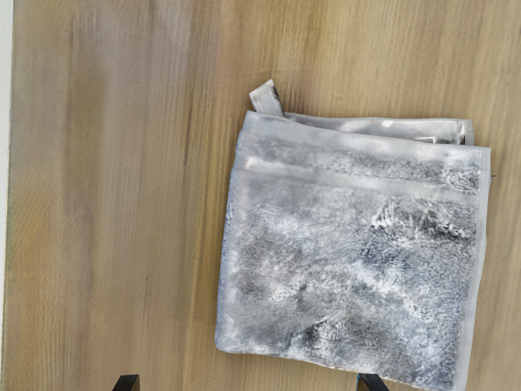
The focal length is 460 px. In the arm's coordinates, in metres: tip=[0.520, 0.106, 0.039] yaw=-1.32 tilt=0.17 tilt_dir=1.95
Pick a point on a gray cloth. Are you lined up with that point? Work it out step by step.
Gray cloth: pixel (404, 216)
Going straight down, the gripper lands at: (274, 288)
Error right in the image ≈ 0.086 m
Error up in the image ≈ 0.054 m
Image right, in the arm's axes = (cos(yaw), sin(yaw)) = (cos(-1.32), sin(-1.32)) = (0.248, -0.969)
Image up, in the arm's axes = (-sin(yaw), cos(yaw)) = (0.969, 0.248)
Move = error right × image right + error up × image up = 0.086 × (0.248, -0.969) + 0.054 × (0.969, 0.248) = (0.074, -0.070) m
Goal = tip + move = (0.520, 0.106) + (0.074, -0.070) = (0.594, 0.036) m
Length of the move = √(0.074² + (-0.070)²) = 0.102 m
Lined up (within 0.02 m)? 0.102 ≥ 0.02, so no
